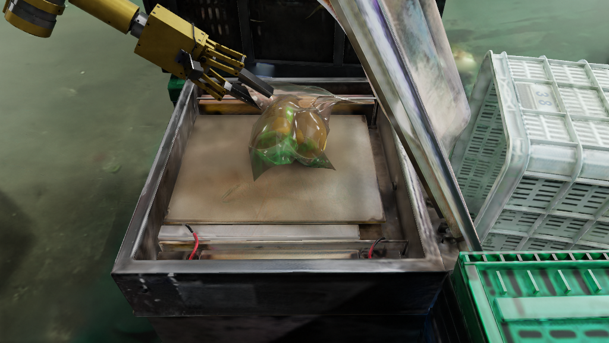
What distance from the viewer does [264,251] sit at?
567 mm

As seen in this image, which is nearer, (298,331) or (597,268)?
(597,268)

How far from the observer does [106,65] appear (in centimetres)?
210.8

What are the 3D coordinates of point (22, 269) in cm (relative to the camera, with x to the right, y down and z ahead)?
(-87.8, 30.4, 123.1)

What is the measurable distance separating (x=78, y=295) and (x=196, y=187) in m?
0.779

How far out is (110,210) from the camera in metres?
1.397

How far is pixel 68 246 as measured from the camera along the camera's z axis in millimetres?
1289

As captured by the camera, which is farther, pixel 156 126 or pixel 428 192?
pixel 156 126

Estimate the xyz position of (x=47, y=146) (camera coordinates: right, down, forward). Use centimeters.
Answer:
(-106.8, -10.2, 164.2)

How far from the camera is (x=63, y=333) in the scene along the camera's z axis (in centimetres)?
108.8

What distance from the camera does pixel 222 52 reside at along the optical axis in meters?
0.873

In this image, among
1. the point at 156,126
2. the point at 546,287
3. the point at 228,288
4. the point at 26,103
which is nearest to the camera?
the point at 546,287

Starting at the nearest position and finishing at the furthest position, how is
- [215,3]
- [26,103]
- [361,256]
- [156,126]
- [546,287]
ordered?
[546,287] → [361,256] → [215,3] → [156,126] → [26,103]

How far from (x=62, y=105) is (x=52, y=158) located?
382 millimetres

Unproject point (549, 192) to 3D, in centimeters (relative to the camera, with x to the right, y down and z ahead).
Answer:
(48.4, 4.2, 78.0)

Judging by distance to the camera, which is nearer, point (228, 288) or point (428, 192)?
point (428, 192)

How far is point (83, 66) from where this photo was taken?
209.6cm

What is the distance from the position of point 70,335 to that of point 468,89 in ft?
6.148

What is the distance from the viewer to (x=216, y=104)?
79.1 cm

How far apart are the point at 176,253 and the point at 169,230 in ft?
0.141

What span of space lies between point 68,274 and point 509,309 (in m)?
1.251

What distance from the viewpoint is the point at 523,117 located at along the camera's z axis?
2.601 feet

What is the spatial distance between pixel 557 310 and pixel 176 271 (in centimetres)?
42.9
